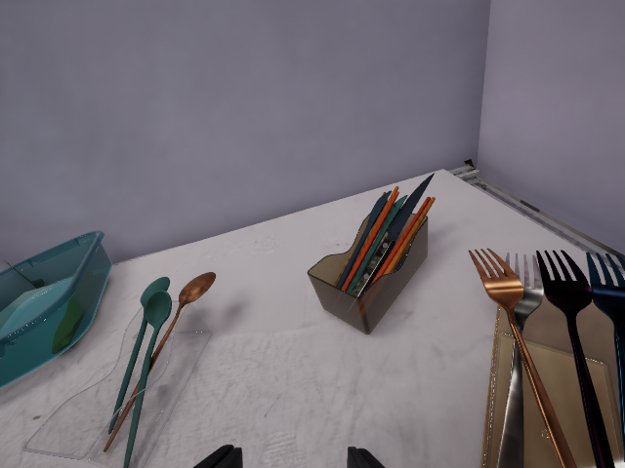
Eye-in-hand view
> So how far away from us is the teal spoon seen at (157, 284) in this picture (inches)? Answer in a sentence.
The teal spoon seen at (157, 284) sits 14 inches from the camera.
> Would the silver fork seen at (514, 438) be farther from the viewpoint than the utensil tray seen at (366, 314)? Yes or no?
No
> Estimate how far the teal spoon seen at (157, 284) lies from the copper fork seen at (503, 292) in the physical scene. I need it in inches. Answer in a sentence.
Measured point to point, the copper fork seen at (503, 292) and the teal spoon seen at (157, 284) are 16 inches apart.
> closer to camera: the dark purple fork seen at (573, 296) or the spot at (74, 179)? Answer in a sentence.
Depth-wise, of the dark purple fork seen at (573, 296) and the spot at (74, 179), the nearer is the dark purple fork seen at (573, 296).
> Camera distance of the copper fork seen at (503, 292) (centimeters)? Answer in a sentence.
Along the camera's viewing axis, the copper fork seen at (503, 292) is 20 centimeters out.
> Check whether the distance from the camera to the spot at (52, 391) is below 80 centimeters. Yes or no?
Yes
